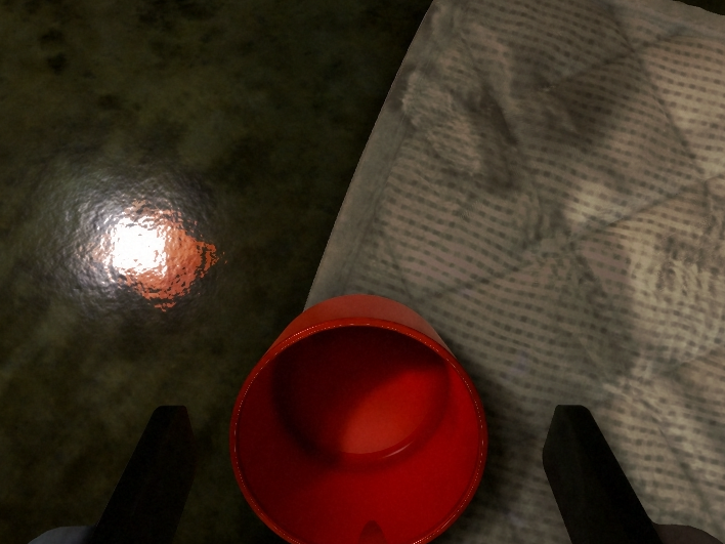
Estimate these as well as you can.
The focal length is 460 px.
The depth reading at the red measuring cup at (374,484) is 12.1 centimetres.
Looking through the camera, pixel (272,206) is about 15.3 centimetres away.
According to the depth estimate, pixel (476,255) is 14.1 centimetres from the camera.
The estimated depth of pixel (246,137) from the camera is 15.7 centimetres.
